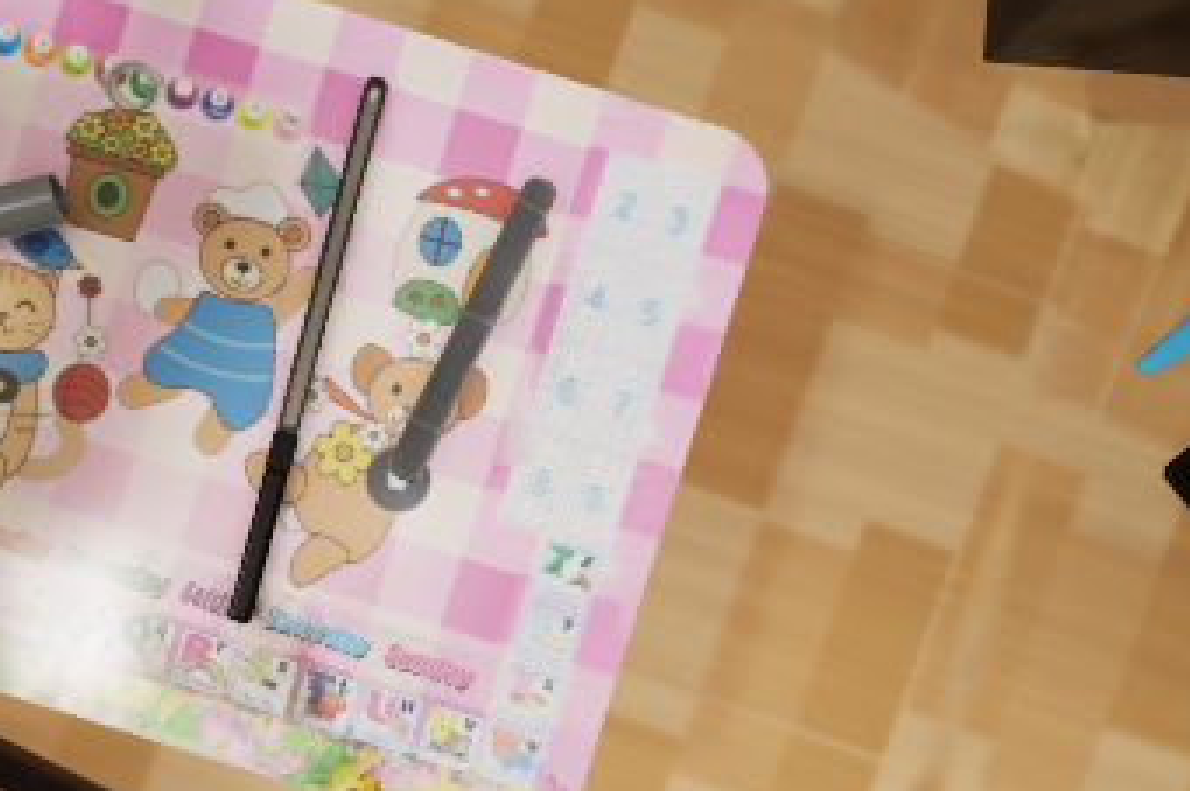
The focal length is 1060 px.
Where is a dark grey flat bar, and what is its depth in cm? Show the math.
Pixel: (411, 467)
Edges: (399, 479), (546, 179)
Apparent size = sqrt((546 - 399)^2 + (479 - 179)^2) = 334 px
Actual size ≈ 18.2 cm
Depth = focal length * actual size / apparent size = 1060 * 18.2 / 334 = 57.8 cm
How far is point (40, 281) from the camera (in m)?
0.580
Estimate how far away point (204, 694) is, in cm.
57.6
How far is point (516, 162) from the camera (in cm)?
58.1
